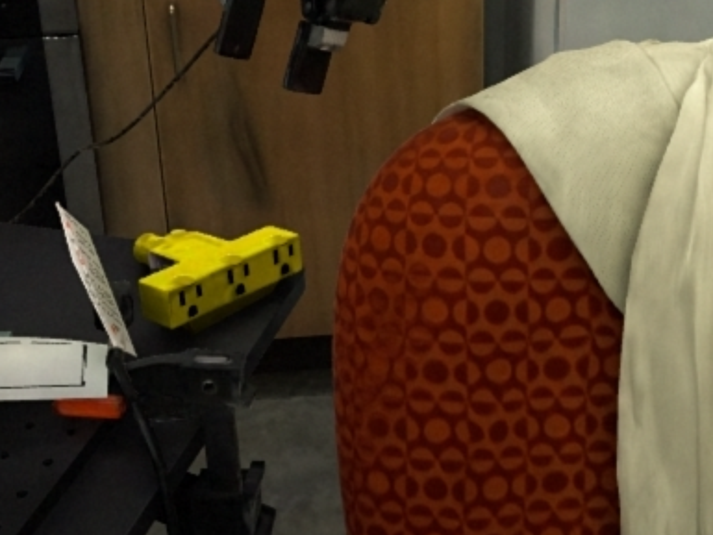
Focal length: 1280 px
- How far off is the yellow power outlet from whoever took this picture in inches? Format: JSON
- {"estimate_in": 31.1}
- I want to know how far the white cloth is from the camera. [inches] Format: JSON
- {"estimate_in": 23.4}
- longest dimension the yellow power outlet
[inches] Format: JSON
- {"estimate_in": 3.9}
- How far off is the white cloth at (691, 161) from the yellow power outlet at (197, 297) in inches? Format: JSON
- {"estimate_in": 13.6}
